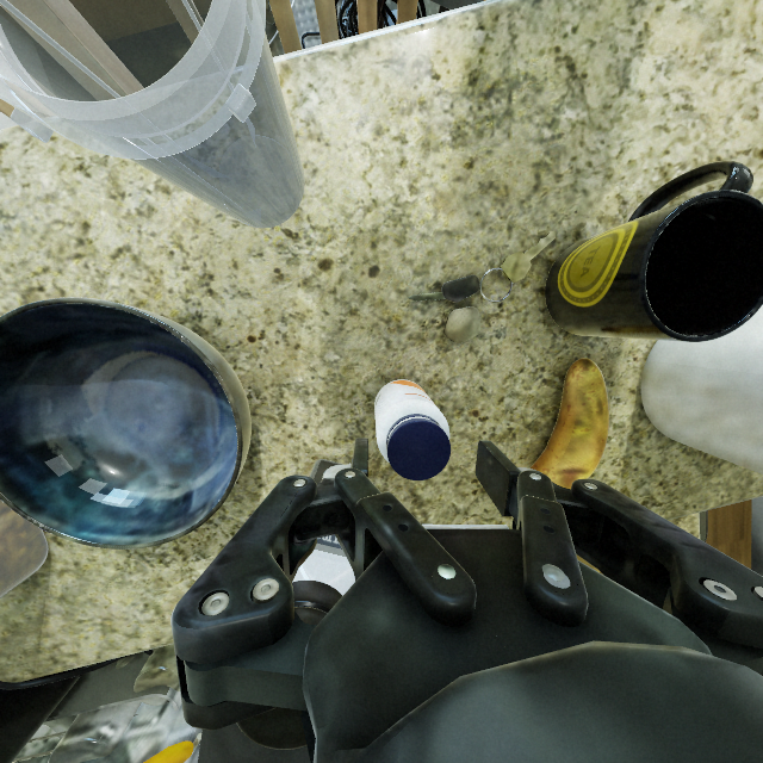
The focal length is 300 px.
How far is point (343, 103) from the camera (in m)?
0.232
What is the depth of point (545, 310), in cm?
27.0
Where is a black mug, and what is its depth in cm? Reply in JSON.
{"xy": [712, 277], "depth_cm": 20.4}
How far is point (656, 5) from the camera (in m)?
0.229
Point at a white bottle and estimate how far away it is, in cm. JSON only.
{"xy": [404, 404], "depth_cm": 19.5}
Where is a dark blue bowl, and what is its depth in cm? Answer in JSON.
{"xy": [122, 391], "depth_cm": 26.1}
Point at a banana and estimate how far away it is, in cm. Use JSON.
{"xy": [585, 425], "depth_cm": 25.9}
